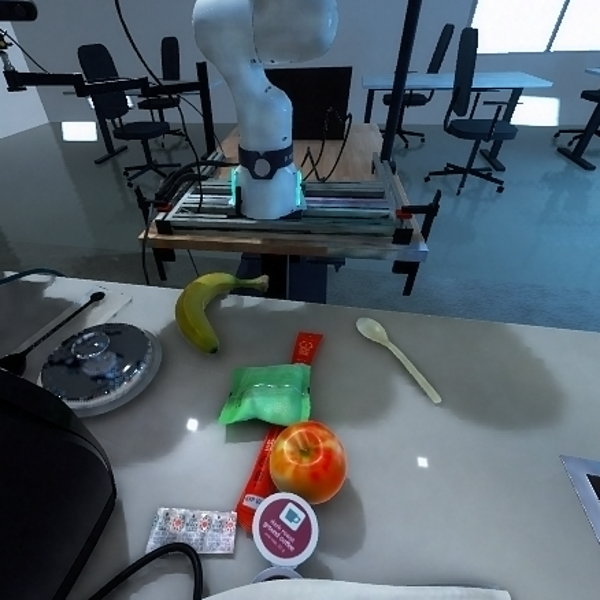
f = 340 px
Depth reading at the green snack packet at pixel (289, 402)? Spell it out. three hundred sixty-three millimetres
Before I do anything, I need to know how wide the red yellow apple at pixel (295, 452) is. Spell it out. sixty-six millimetres
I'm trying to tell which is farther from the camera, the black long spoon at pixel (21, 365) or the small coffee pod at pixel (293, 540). the black long spoon
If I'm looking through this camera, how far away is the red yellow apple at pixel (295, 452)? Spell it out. two hundred ninety-nine millimetres
